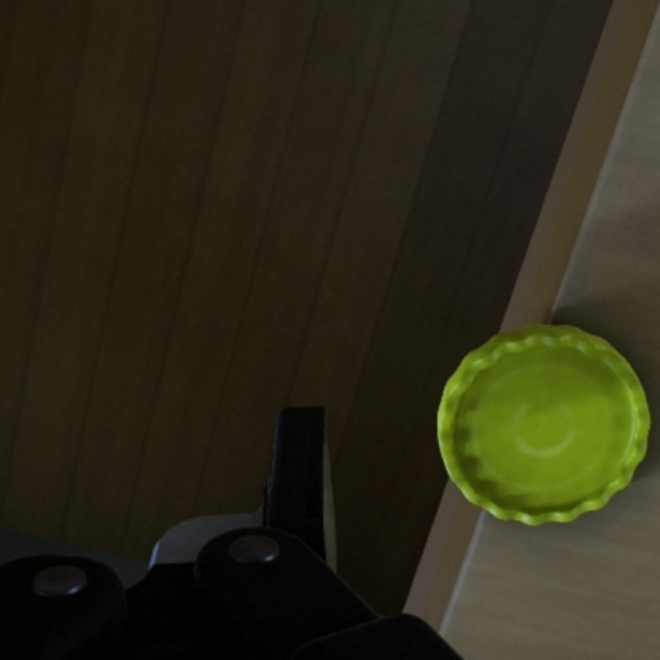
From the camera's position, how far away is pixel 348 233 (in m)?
0.95

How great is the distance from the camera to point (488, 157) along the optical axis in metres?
0.92

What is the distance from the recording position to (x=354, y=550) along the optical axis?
3.435 ft

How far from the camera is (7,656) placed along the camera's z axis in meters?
0.10

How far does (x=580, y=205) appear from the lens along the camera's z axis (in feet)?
0.59

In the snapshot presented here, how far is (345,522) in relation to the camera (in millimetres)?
1037

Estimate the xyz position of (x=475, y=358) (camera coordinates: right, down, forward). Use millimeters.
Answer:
(22, 4, 179)

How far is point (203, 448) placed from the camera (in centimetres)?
101.5

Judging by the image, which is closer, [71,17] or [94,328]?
[71,17]

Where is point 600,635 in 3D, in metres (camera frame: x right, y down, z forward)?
(0.046, 0.052, 0.202)

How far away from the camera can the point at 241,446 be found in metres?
1.01

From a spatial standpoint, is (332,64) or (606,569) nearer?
(606,569)

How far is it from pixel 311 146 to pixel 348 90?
5.0 centimetres

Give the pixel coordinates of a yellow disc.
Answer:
(536, 439)

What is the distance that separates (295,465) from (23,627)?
0.04 m

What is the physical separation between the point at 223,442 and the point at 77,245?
0.20 metres

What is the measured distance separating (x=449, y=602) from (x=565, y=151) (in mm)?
80
